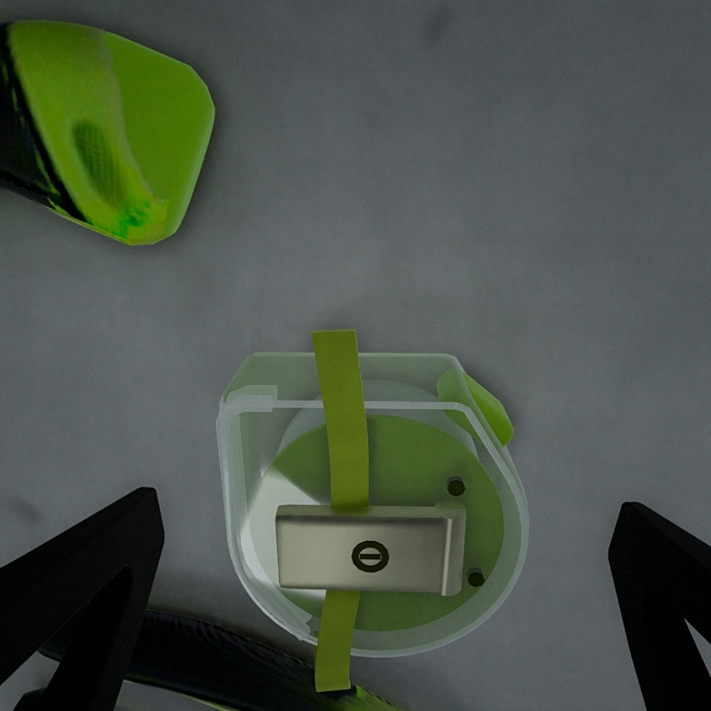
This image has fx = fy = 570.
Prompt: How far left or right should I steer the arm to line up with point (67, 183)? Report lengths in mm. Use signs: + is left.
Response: 55

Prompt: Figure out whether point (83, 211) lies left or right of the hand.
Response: left

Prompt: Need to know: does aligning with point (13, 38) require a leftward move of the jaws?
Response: yes

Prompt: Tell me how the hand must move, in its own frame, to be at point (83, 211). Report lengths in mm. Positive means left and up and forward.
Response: [54, 55, 16]

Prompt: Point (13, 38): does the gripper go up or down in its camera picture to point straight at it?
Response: up

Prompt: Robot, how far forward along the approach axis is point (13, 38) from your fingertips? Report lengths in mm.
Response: 20

